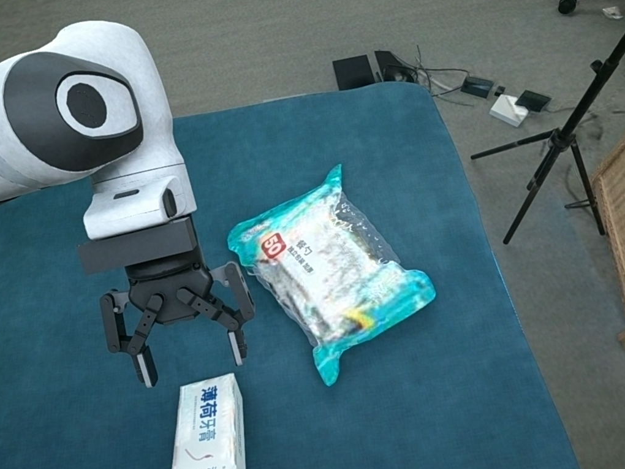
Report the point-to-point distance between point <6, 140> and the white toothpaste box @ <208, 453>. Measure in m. 0.309
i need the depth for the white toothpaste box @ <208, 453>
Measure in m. 0.420
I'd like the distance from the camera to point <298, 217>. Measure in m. 0.586
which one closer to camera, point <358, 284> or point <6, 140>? point <6, 140>
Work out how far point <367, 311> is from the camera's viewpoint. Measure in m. 0.532
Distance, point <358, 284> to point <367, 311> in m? 0.033
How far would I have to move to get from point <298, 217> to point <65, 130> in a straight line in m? 0.318
